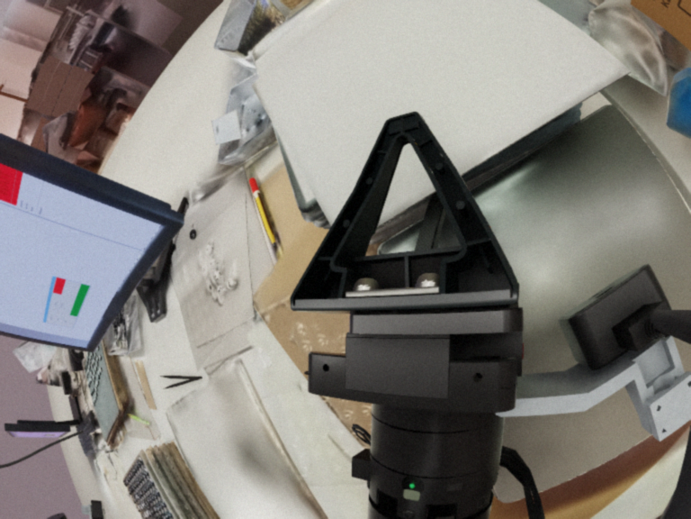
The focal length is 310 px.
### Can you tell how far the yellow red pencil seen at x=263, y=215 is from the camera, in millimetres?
342 mm

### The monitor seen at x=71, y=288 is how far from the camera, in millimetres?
317 mm

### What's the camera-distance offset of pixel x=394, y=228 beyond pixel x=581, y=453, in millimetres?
119 mm

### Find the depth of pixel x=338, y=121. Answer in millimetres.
177 mm

